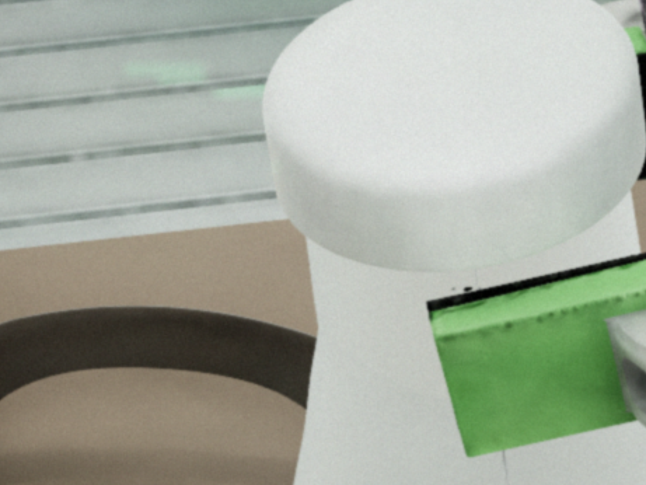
**Question:** depth from camera for the point at [23, 241]
**Answer:** 46.7 in

**Question:** closest to cam between the point at [282, 381] and the point at [446, 222]?
**Answer:** the point at [446, 222]

**Question:** Give the range difference of the point at [250, 86] relative to the point at [272, 335].
**Answer:** 16.7 in

**Question:** Estimate the distance from the camera to the point at [216, 331].
**Answer:** 32.8 in

**Question:** camera to the point at [84, 25] distance pls
**Answer:** 50.6 in

**Question:** Between the point at [84, 25] and the point at [272, 335], how far is it?
**Answer:** 18.3 in

**Question:** How far off is the point at [216, 331] from the point at [23, 241]?
**Answer:** 14.2 in

**Question:** distance from the point at [250, 86] to the point at [282, 381]?
**Answer:** 17.0 in

